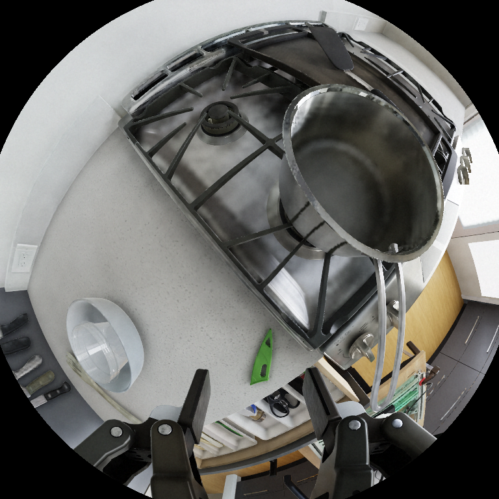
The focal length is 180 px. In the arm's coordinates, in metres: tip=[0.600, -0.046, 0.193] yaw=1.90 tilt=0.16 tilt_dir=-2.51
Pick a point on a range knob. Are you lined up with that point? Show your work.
Range knob: at (360, 344)
Where the gripper would land: (258, 306)
Gap right in the image ~ 0.149 m
Gap up in the image ~ -0.057 m
Image right, in the arm's axes = (cos(yaw), sin(yaw)) = (cos(1.90), sin(1.90)) = (-0.323, 0.946)
Image up, in the arm's axes = (-sin(yaw), cos(yaw)) = (-0.946, -0.323)
Move = gap right * image right + gap up * image up = 0.149 * (-0.323, 0.946) + (-0.057) * (-0.946, -0.323) = (0.006, 0.159) m
New position = tip + move = (0.600, -0.046) + (0.006, 0.159) = (0.606, 0.113) m
Length of the move = sqrt(0.006**2 + 0.159**2) = 0.159 m
Lined up (within 0.02 m)? 0.159 >= 0.02, so no
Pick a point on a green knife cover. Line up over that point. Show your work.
Green knife cover: at (264, 356)
Where the gripper would land: (258, 306)
Gap right in the image ~ 0.010 m
Gap up in the image ~ -0.079 m
Image right, in the arm's axes = (cos(yaw), sin(yaw)) = (cos(1.90), sin(1.90)) = (-0.323, 0.946)
Image up, in the arm's axes = (-sin(yaw), cos(yaw)) = (-0.946, -0.323)
Move = gap right * image right + gap up * image up = 0.010 * (-0.323, 0.946) + (-0.079) * (-0.946, -0.323) = (0.072, 0.035) m
New position = tip + move = (0.600, -0.046) + (0.072, 0.035) = (0.672, -0.011) m
Length of the move = sqrt(0.072**2 + 0.035**2) = 0.080 m
Lined up already (within 0.02 m)? 0.080 >= 0.02, so no
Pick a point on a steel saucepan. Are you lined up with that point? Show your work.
Steel saucepan: at (348, 147)
Where the gripper would land: (258, 306)
Gap right in the image ~ 0.128 m
Gap up in the image ~ 0.221 m
Image right, in the arm's axes = (cos(yaw), sin(yaw)) = (cos(1.90), sin(1.90)) = (-0.323, 0.946)
Image up, in the arm's axes = (-sin(yaw), cos(yaw)) = (-0.946, -0.323)
Move = gap right * image right + gap up * image up = 0.128 * (-0.323, 0.946) + 0.221 * (-0.946, -0.323) = (-0.250, 0.050) m
New position = tip + move = (0.600, -0.046) + (-0.250, 0.050) = (0.350, 0.004) m
Length of the move = sqrt((-0.250)**2 + 0.050**2) = 0.255 m
Lined up (within 0.02 m)? 0.255 >= 0.02, so no
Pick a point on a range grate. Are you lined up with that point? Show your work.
Range grate: at (325, 332)
Where the gripper would land: (258, 306)
Gap right in the image ~ 0.089 m
Gap up in the image ~ -0.028 m
Image right, in the arm's axes = (cos(yaw), sin(yaw)) = (cos(1.90), sin(1.90)) = (-0.323, 0.946)
Image up, in the arm's axes = (-sin(yaw), cos(yaw)) = (-0.946, -0.323)
Move = gap right * image right + gap up * image up = 0.089 * (-0.323, 0.946) + (-0.028) * (-0.946, -0.323) = (-0.002, 0.093) m
New position = tip + move = (0.600, -0.046) + (-0.002, 0.093) = (0.598, 0.047) m
Length of the move = sqrt((-0.002)**2 + 0.093**2) = 0.093 m
Lined up (within 0.02 m)? 0.093 >= 0.02, so no
